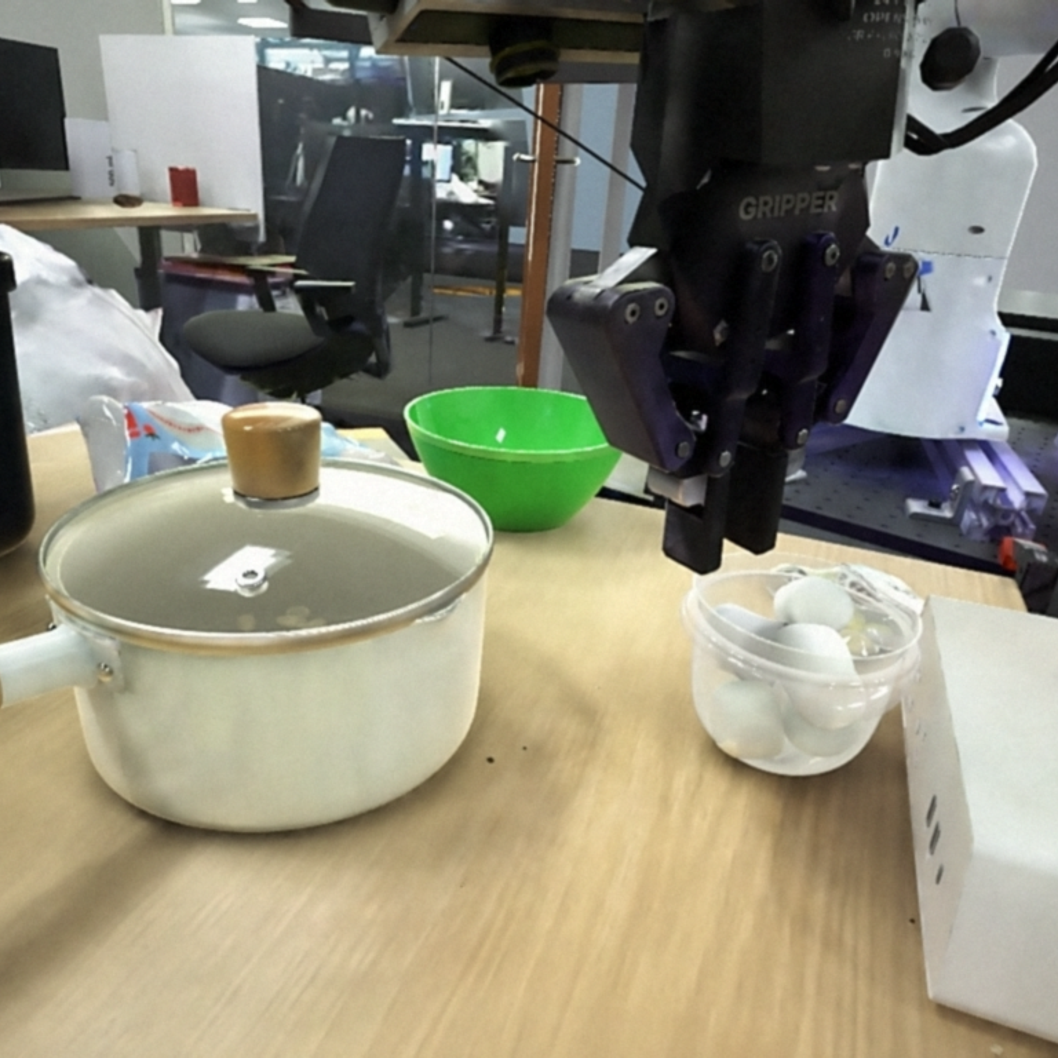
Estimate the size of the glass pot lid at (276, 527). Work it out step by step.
True size ≈ 17.1 cm
Opposite edges: (37, 554), (479, 505)
Size in pixels = √((479 − 37)² + (554 − 505)²) = 445 px
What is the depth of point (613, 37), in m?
0.278
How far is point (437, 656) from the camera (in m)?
0.290
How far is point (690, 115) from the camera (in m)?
0.205
